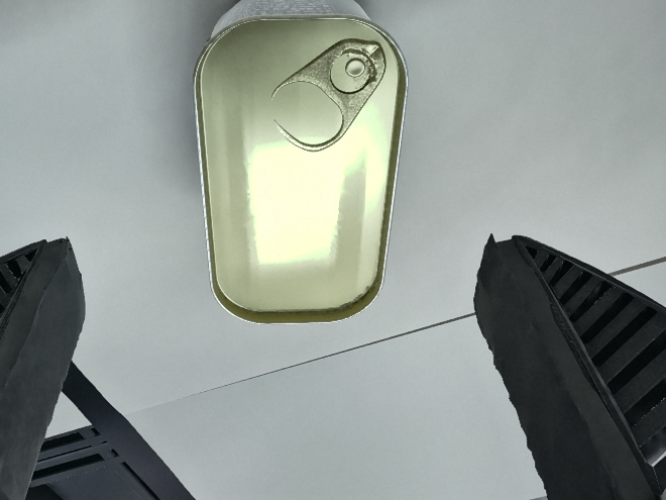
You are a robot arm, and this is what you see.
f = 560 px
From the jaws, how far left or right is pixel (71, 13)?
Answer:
Left by 67 mm
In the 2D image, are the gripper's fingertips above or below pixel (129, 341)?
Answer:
Above
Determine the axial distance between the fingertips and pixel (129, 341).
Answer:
Approximately 78 mm
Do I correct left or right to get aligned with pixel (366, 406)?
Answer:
Right
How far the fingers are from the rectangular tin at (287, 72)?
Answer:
Approximately 52 mm
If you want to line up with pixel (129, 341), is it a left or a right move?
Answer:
Left
